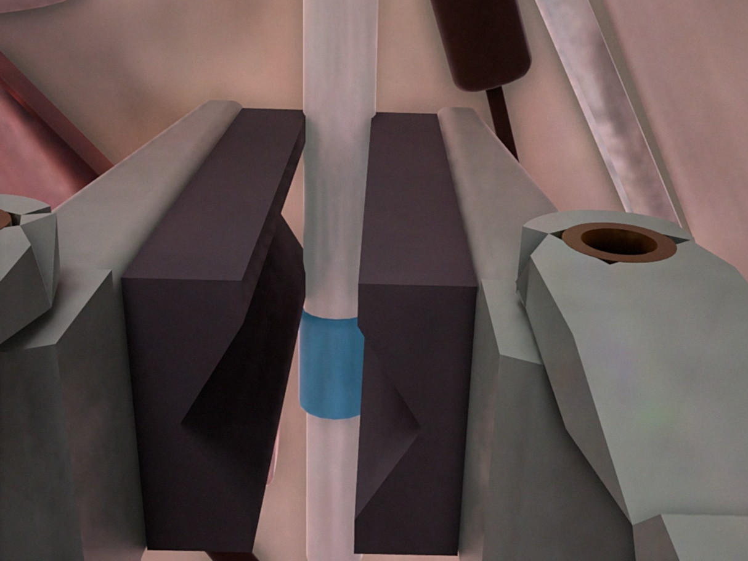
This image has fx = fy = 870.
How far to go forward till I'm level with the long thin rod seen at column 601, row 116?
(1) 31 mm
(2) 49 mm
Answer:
1
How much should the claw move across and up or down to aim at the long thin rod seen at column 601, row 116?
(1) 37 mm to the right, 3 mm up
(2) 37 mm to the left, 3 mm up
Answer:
1
